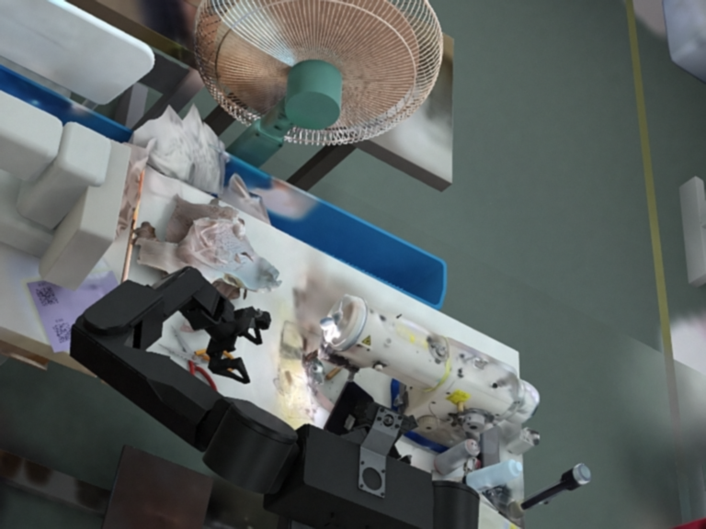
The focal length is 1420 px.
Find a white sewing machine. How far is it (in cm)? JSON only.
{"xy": [438, 396], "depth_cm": 304.8}
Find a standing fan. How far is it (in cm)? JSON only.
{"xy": [321, 107], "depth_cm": 313.1}
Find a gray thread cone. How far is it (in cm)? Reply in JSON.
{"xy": [443, 466], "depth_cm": 315.3}
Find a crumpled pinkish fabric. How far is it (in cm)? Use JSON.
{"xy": [212, 260], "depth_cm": 295.4}
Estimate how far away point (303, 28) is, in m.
3.084
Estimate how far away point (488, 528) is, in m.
2.980
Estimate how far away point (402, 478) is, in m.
2.362
